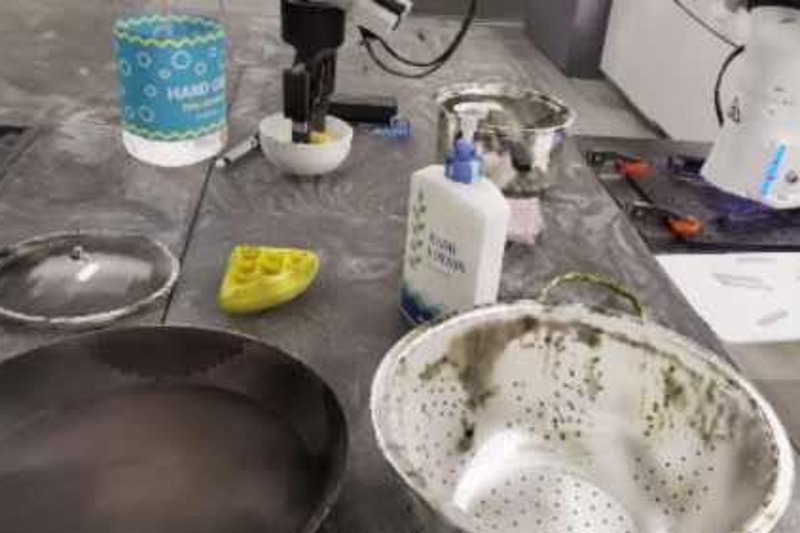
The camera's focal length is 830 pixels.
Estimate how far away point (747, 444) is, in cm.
51.2
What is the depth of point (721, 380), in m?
0.541
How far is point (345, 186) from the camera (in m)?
1.010
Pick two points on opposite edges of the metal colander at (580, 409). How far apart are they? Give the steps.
Physical size: about 24.5 cm
Edge pixels: (370, 409), (772, 409)
Apparent size = 772 - 370 = 402 px
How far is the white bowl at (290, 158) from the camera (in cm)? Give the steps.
Physical size: about 10.5 cm
Edge pixels: (261, 143), (350, 146)
Apparent size = sqrt((350 - 261)^2 + (146 - 143)^2) = 89 px
Depth = focal length * physical size / apparent size = 830 * 10.5 / 89 = 97.9 cm
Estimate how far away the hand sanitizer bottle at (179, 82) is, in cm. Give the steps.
Physical size: about 11.8 cm
Edge pixels: (119, 83), (225, 82)
Apparent size = sqrt((225 - 119)^2 + (83 - 82)^2) = 106 px
Depth = focal length * physical size / apparent size = 830 * 11.8 / 106 = 92.4 cm
